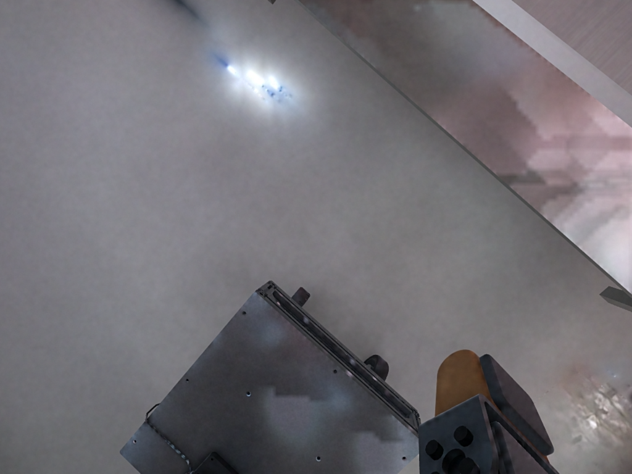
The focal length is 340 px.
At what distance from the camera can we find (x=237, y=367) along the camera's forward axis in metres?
0.83

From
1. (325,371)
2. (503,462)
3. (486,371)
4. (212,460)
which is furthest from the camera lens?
(212,460)

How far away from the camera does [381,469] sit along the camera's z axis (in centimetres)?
79.2

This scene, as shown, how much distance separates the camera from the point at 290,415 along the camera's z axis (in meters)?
0.82

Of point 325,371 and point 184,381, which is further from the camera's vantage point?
point 184,381

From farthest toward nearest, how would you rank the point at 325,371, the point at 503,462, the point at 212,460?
the point at 212,460
the point at 325,371
the point at 503,462

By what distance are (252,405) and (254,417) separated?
3.0cm

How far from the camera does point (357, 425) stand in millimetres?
792

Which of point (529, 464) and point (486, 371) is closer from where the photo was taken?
point (529, 464)

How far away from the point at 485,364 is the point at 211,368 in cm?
85.1

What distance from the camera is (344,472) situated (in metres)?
0.81

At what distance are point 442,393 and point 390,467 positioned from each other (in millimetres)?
854

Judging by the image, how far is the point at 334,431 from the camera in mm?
802

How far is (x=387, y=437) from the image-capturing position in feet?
2.57

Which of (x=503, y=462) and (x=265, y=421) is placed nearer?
(x=503, y=462)

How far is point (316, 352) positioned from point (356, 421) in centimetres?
18.7

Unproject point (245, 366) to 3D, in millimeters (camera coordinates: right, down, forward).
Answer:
(-172, 317, 824)

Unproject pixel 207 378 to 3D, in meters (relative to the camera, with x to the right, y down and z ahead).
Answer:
(-0.273, 0.356, 0.843)

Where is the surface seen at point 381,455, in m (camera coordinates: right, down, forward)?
(0.153, 0.513, 0.789)

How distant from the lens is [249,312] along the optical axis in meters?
0.81

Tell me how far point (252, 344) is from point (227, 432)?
0.795 ft

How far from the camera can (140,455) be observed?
2.927 ft

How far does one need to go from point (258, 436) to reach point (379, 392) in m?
0.32
